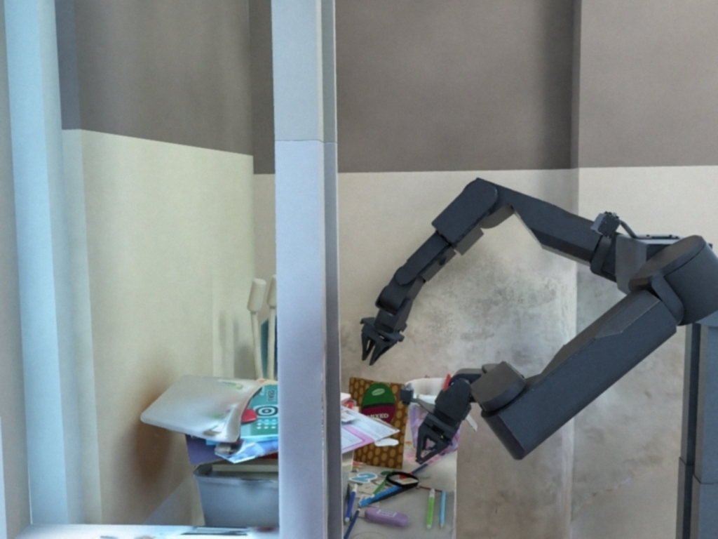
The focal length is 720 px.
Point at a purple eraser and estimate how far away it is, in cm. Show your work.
Location: (369, 515)
Edge pixels: (364, 512), (408, 522)
Size in pixels = sqrt((408 - 364)^2 + (522 - 512)^2) = 45 px
Real size: about 8.3 cm
Distance = focal length * real size / size in pixels = 720 * 8.3 / 45 = 132.8 cm
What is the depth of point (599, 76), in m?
1.677
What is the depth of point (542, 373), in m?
1.149
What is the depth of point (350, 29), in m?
1.870
